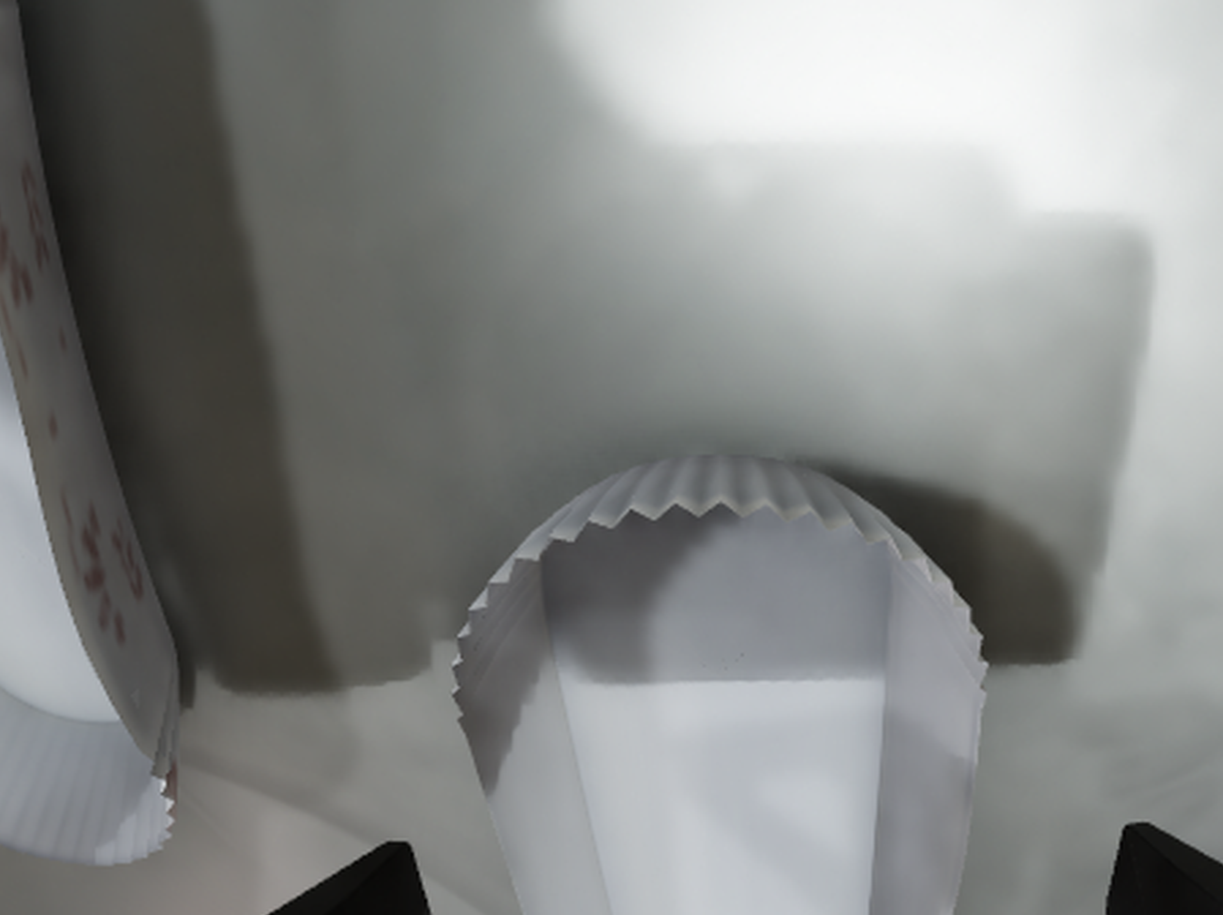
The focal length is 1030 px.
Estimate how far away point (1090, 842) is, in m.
0.178
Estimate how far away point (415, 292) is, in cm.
11.5
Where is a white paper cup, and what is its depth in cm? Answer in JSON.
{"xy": [758, 744], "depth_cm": 15.8}
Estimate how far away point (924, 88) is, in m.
0.103
